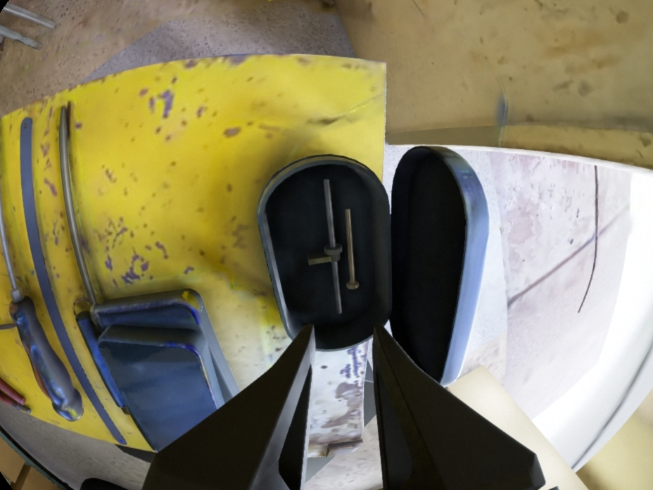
I want to know how far the long screw @ (352, 286) is from the camera. Report lengths in mm. Leave out the unit.
=> 157
Please report the distance between the lens and the small metal pin @ (316, 258). Report lengths in mm. Leave out the unit.
=> 147
What's the distance from my viewpoint to the black handled long screwdriver @ (62, 120) (mm)? Leave out the unit.
=> 103
Along the viewing direction, how far away is the long flat hacksaw blade @ (74, 362) (mm)? Leave out the unit.
=> 156
Distance of the surface at (414, 236) from the lens (mm)? Leave out the unit.
=> 127
Need the farther of the surface at (267, 207) and the surface at (306, 346) from the camera.
=> surface at (267, 207)
Is the surface at (177, 310) or the surface at (393, 377) the nearer one?
=> surface at (393, 377)
